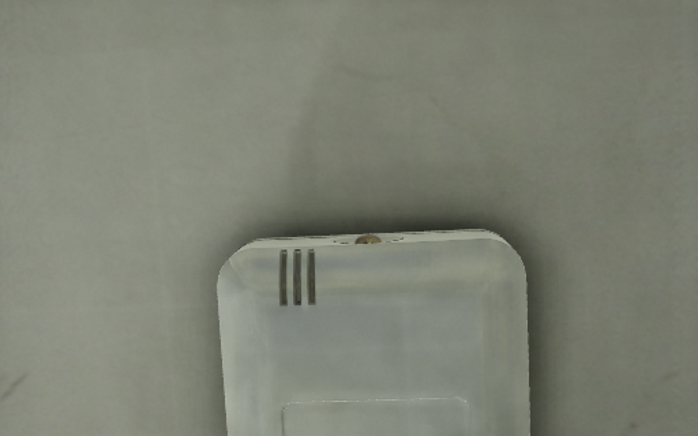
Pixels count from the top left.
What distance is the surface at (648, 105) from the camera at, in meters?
0.131 meters.
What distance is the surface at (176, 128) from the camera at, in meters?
0.137 meters.
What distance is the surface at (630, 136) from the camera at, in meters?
0.132 meters.
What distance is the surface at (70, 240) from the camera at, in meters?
0.141 meters.
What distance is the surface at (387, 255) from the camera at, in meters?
0.120 meters.
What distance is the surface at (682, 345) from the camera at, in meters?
0.137 meters.
